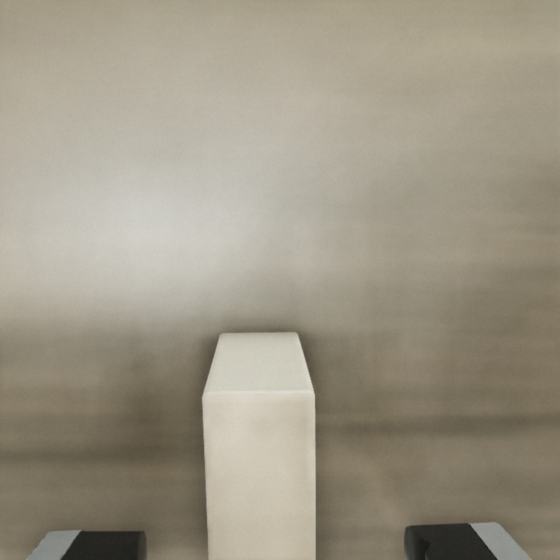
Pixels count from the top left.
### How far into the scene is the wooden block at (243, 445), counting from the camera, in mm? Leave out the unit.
63

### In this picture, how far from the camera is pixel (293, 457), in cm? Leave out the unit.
6

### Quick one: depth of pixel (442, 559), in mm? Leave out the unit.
70

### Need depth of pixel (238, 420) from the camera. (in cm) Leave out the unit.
6

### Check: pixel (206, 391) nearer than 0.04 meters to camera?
No

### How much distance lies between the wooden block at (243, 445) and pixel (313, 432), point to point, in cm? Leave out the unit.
1

